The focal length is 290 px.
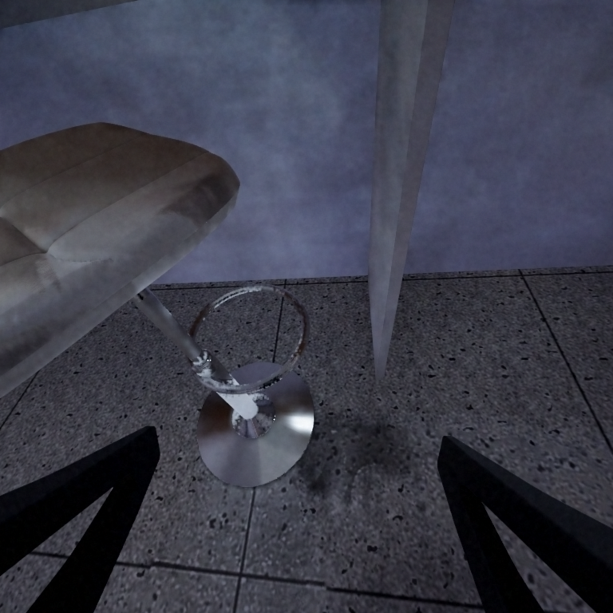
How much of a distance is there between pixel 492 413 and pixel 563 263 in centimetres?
70.9

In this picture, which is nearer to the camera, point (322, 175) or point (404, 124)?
point (404, 124)

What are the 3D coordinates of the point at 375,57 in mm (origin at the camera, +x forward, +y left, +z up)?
(662, -159, 574)

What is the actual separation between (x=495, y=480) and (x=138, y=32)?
98.7 cm

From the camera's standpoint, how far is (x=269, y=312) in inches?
46.92

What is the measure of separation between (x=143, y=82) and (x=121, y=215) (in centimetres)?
70.1

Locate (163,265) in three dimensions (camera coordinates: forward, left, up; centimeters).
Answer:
(26.3, 13.2, 3.8)

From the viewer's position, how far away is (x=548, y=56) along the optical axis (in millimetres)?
639

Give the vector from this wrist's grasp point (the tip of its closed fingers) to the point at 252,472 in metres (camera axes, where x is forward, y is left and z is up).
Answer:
(0.729, 0.153, -0.433)

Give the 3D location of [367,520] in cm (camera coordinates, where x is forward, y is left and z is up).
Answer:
(73.8, -15.7, -55.2)

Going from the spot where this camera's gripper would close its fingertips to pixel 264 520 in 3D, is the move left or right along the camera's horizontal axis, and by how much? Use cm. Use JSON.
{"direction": "left", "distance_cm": 11.0}

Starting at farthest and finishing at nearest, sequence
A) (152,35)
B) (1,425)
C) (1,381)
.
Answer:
(1,425) > (152,35) > (1,381)

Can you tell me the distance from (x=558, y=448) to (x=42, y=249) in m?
1.154

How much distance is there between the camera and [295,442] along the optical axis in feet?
2.833

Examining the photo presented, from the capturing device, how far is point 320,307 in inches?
46.08

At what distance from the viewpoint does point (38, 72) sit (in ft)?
2.392

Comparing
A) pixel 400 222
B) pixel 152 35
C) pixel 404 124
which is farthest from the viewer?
pixel 152 35

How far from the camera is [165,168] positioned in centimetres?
36.1

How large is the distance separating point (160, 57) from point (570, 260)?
1.483m

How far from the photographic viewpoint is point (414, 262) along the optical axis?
116.0cm

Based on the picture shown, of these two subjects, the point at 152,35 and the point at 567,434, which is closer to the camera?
the point at 152,35

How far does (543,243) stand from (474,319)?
0.374 meters

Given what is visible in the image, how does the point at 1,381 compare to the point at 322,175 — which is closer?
the point at 1,381

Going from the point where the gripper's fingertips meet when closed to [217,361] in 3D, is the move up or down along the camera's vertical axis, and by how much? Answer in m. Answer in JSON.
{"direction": "down", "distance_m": 0.071}

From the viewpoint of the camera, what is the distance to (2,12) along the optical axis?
0.610m

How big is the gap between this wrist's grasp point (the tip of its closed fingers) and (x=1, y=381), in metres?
0.219

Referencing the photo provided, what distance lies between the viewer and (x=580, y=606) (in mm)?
605
